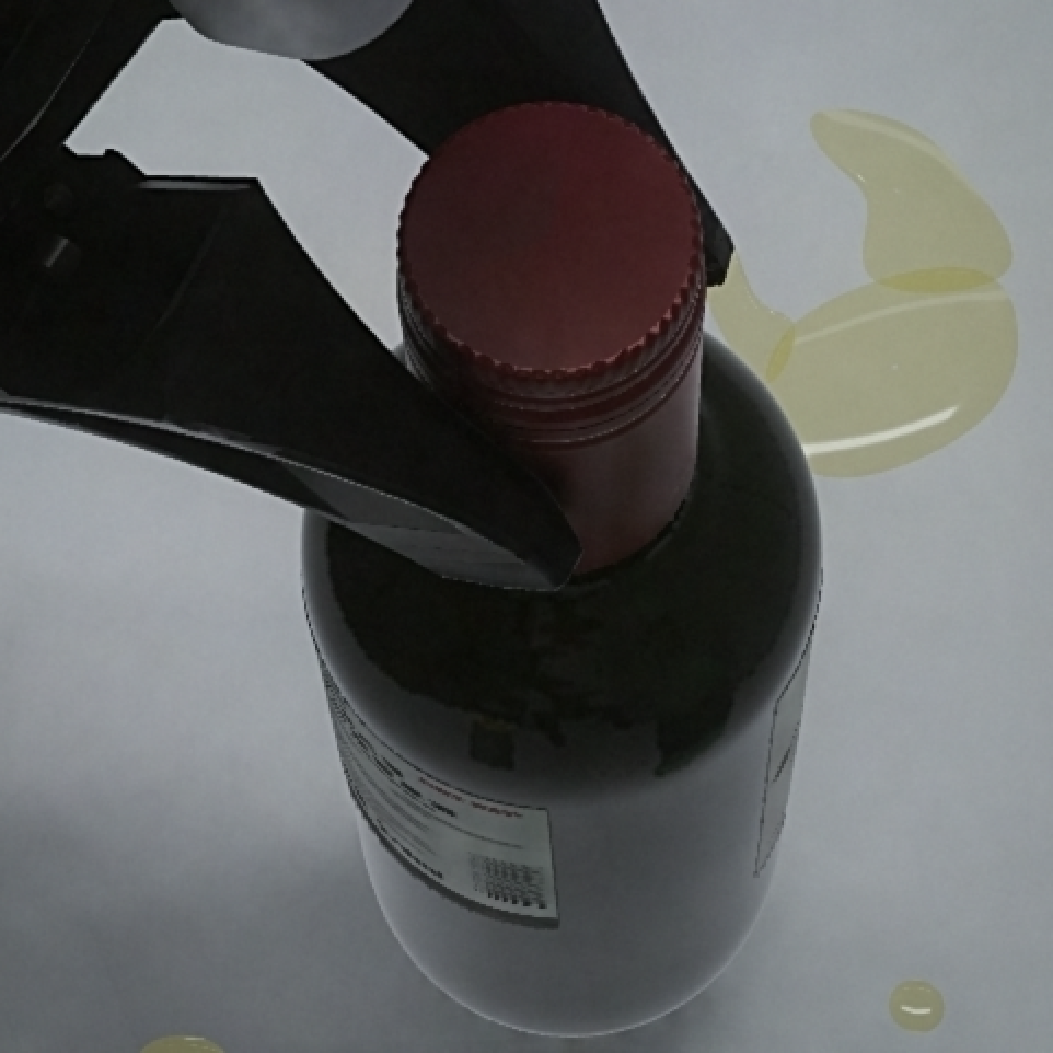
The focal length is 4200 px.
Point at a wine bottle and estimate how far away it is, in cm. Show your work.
Pixel: (581, 903)
Endpoints: (324, 688), (809, 663)
Apparent size = √((809 - 324)² + (688 - 663)²) = 486 px
Physical size ≈ 5.7 cm
Distance = focal length × physical size / apparent size = 4200 × 5.7 / 486 = 49.3 cm
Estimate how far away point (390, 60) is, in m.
0.425
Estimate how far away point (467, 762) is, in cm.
47.6
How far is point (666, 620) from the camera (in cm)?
46.4
